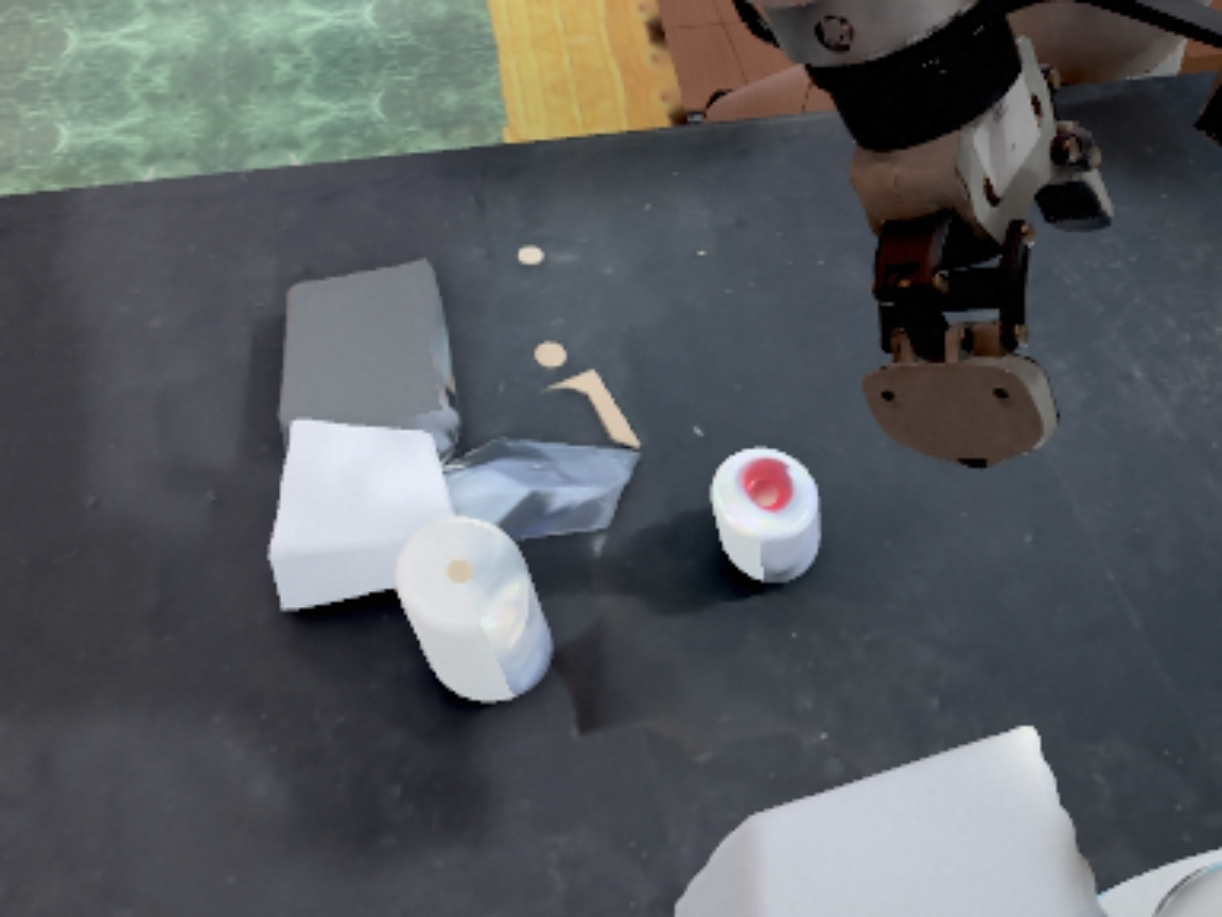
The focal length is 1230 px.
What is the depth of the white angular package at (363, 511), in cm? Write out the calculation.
Physical size ≈ 8.5 cm
Opposite edges: (356, 595), (372, 427)
Size in pixels = √((372 − 356)² + (595 − 427)²) = 169 px
Depth = focal length × physical size ÷ size in pixels = 1230 × 8.5 ÷ 169 = 61.9 cm
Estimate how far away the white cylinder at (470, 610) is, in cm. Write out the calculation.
Physical size ≈ 5.7 cm
Opposite edges: (416, 635), (531, 583)
Size in pixels = √((531 − 416)² + (635 − 583)²) = 126 px
Depth = focal length × physical size ÷ size in pixels = 1230 × 5.7 ÷ 126 = 55.6 cm
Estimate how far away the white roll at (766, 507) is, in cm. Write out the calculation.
Physical size ≈ 7.0 cm
Opposite edges: (766, 449), (766, 582)
Size in pixels = 582 − 449 = 133 px
Depth = focal length × physical size ÷ size in pixels = 1230 × 7.0 ÷ 133 = 64.7 cm
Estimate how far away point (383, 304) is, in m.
0.701
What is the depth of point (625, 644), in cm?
62.4
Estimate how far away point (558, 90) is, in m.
1.092
